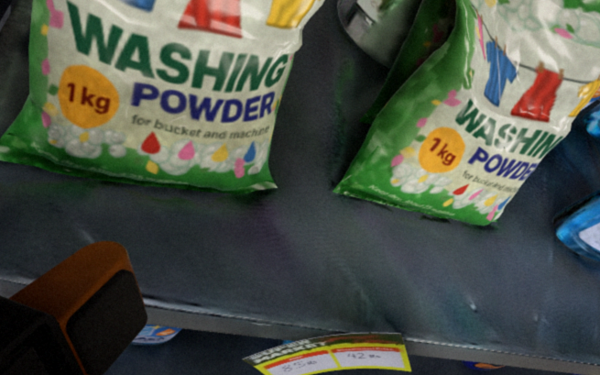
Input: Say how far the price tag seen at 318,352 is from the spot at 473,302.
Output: 0.128 m
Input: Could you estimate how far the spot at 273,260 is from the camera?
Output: 0.296 m
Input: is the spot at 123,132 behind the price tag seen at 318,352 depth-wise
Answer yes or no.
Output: No
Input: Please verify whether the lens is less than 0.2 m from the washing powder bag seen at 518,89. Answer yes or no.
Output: No
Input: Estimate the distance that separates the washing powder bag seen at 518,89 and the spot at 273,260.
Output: 0.199 m
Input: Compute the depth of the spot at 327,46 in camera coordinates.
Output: 0.440 m
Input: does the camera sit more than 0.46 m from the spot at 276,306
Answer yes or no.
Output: No
